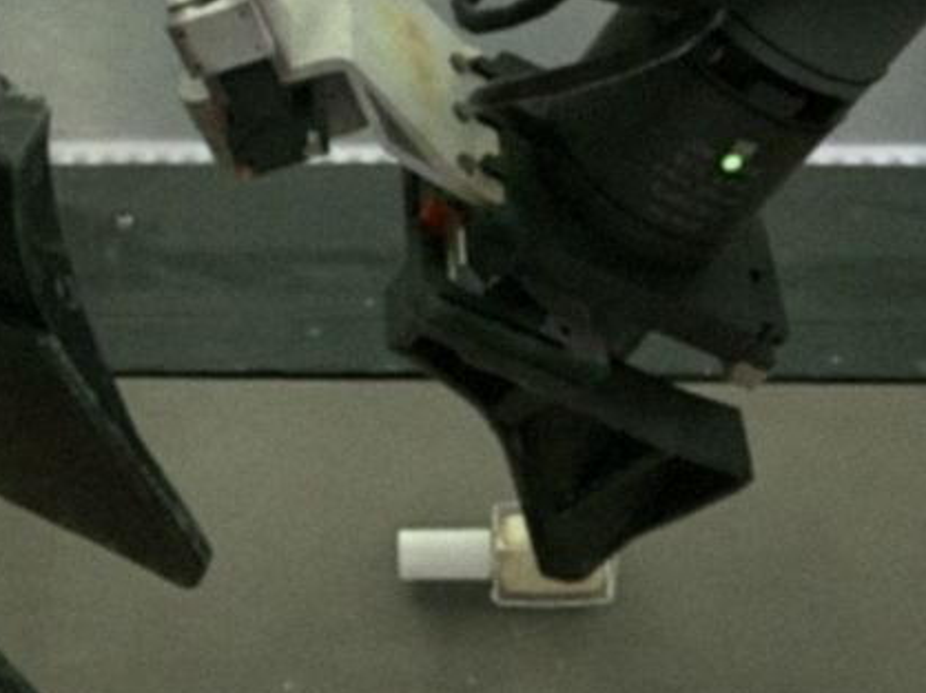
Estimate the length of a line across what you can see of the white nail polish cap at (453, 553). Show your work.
Actual size ≈ 2.8 cm
Endpoints: (398, 553), (491, 553)
Apparent size = 491 − 398 = 93 px
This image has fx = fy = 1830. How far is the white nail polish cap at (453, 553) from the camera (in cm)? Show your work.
Distance = focal length × actual size / apparent size = 1830 × 2.8 / 93 = 55.1 cm
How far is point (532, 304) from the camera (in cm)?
43.2
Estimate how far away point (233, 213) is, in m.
0.69
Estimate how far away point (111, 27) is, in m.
0.78
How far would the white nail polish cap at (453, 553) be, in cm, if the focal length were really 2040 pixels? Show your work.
Distance = focal length × actual size / apparent size = 2040 × 2.8 / 93 = 61.4 cm
